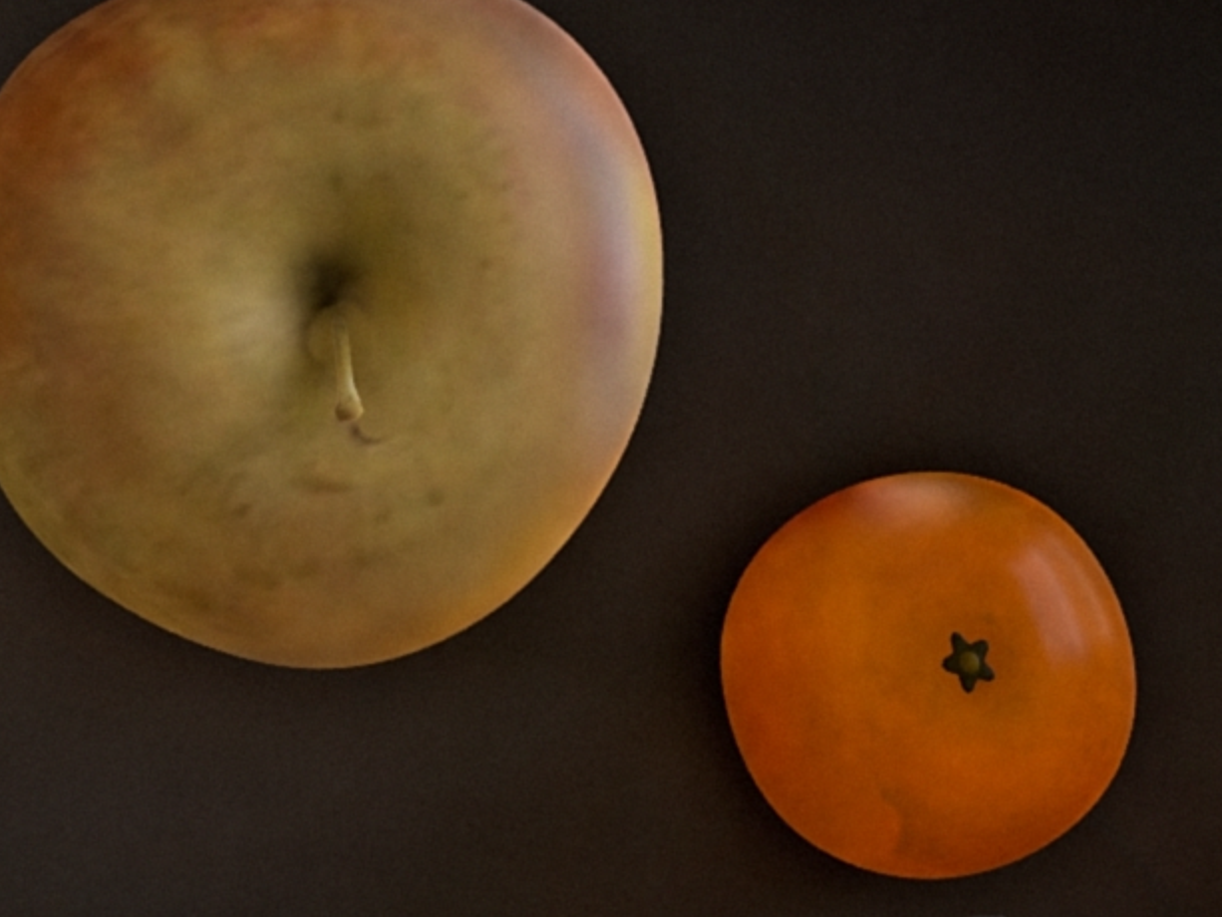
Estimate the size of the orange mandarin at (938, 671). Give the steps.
Real size ≈ 4.5 cm
Edge pixels: (735, 739), (1122, 611)
Size in the image = √((1122 − 735)² + (739 − 611)²) = 408 px
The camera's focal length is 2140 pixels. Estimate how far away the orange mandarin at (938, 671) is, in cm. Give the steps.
Depth = focal length × real size ÷ size in the image = 2140 × 4.5 ÷ 408 = 23.6 cm
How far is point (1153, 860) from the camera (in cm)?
26.6
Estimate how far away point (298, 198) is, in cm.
20.6
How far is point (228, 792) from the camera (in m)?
0.260
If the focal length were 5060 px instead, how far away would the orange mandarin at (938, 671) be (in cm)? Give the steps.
Depth = focal length × real size ÷ size in the image = 5060 × 4.5 ÷ 408 = 55.8 cm
